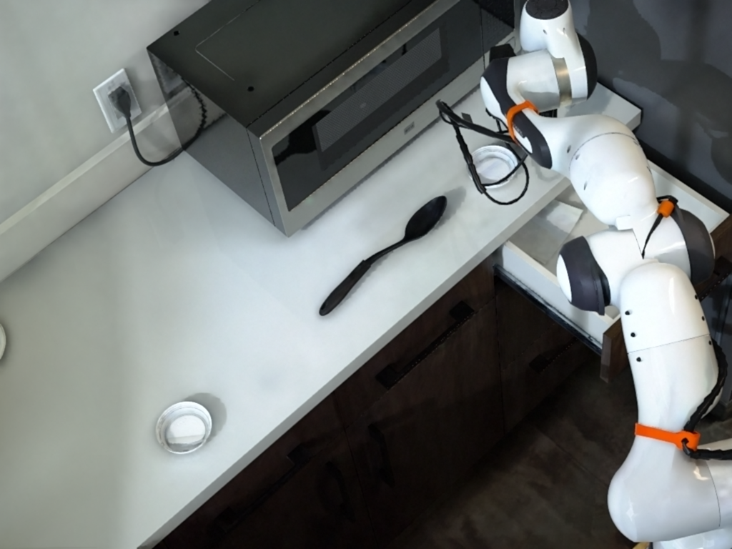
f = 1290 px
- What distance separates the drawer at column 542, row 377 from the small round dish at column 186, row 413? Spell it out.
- Ninety-nine centimetres.
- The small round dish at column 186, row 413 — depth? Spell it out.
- Two hundred fourteen centimetres.
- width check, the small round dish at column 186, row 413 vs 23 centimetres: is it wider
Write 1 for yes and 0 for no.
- 0
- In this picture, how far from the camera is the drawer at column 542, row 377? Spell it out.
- Two hundred eighty-five centimetres.
